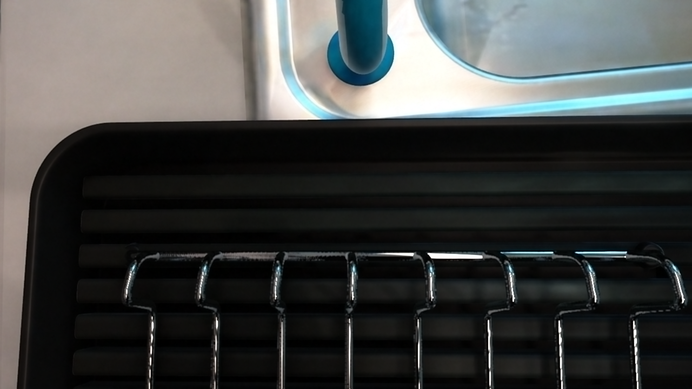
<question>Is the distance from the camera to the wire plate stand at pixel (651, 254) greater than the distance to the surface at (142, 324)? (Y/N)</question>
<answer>N</answer>
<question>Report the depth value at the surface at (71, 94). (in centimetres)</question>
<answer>24.9</answer>
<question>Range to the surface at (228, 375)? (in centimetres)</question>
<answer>19.1</answer>
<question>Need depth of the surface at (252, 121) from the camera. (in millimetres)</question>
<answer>182</answer>
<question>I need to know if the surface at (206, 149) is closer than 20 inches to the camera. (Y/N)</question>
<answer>Y</answer>
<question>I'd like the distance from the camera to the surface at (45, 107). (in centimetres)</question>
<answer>24.9</answer>
